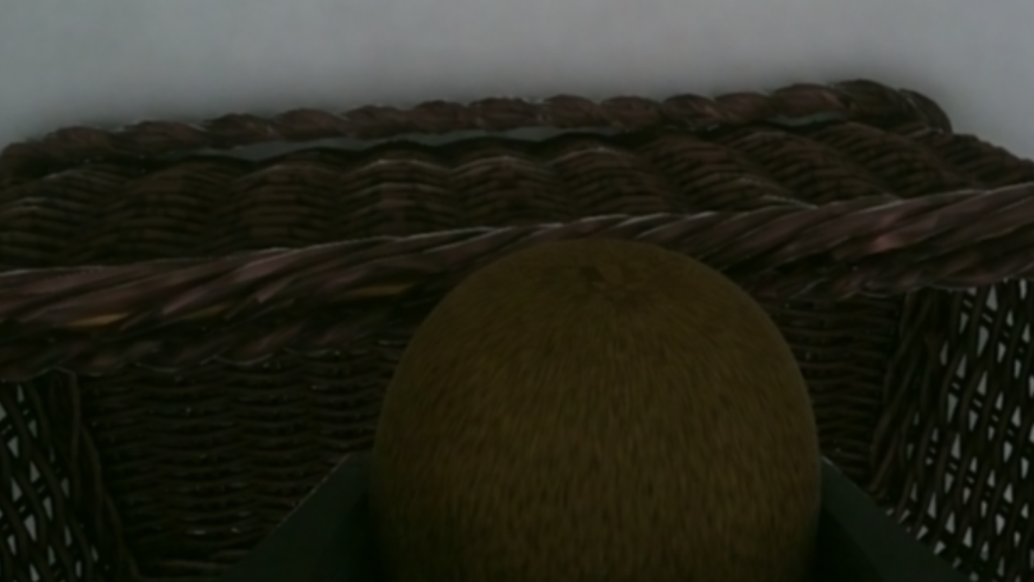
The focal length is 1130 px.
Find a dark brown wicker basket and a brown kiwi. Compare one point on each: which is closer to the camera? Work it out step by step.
Dark brown wicker basket: pixel (825, 187), depth ≈ 22.0 cm
Brown kiwi: pixel (551, 462), depth ≈ 10.9 cm
Depths: 10.9 < 22.0
Answer: brown kiwi
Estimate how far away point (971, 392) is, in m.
0.300
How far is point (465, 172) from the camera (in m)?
0.245
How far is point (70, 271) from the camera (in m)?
0.171
